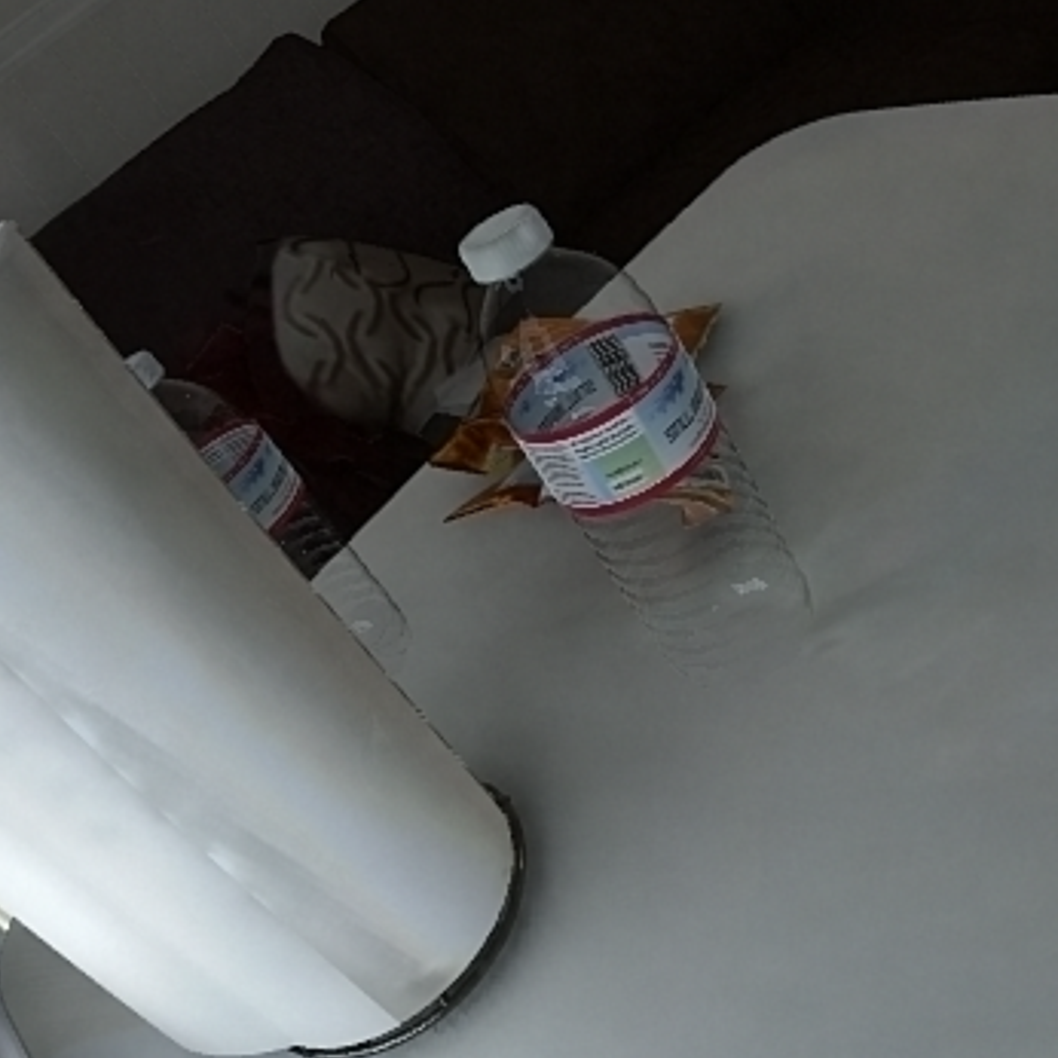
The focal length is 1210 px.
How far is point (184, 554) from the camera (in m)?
0.328
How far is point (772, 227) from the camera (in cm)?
72.2
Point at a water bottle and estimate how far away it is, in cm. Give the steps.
Position in the image: (631, 432)
Opposite edges: (569, 512), (721, 423)
Apparent span = √((721 − 569)² + (512 − 423)²) = 176 px
Physical span ≈ 5.9 cm
Depth = focal length × physical span / apparent span = 1210 × 5.9 / 176 = 40.6 cm
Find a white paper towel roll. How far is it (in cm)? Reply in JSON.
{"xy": [191, 857], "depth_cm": 34.6}
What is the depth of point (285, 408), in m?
1.478
